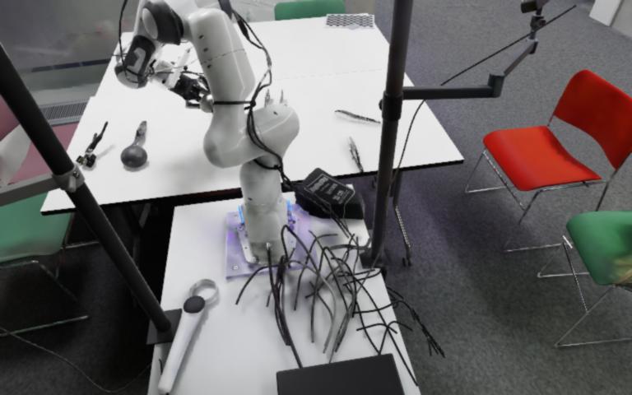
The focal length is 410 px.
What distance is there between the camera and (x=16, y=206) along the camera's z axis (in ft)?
5.928

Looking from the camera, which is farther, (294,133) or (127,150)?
(127,150)

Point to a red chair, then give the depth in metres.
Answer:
(544,164), 1.954 metres

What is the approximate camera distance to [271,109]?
3.315ft

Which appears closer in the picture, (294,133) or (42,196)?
(294,133)

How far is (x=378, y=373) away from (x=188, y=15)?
0.912m

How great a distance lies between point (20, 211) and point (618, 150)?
2.637m

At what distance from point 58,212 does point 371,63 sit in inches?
60.96

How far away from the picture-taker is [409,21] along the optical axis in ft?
2.368

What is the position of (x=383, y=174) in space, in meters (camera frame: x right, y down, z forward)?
(0.158, -0.053, 0.955)

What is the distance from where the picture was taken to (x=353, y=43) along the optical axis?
228.3 cm

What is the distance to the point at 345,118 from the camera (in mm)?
1730

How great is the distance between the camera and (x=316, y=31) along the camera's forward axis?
2408 millimetres

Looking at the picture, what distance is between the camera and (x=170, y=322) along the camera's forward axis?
1038 millimetres

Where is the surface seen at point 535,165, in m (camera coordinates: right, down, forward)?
(1.041, -0.150, 1.942)

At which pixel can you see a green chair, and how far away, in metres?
(604, 248), 1.547 metres

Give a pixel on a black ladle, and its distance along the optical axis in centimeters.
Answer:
[131,155], 149.3 centimeters

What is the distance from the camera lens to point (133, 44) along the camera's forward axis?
3.681 feet

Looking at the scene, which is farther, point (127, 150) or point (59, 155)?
point (127, 150)

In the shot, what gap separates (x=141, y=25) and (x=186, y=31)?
0.237 m
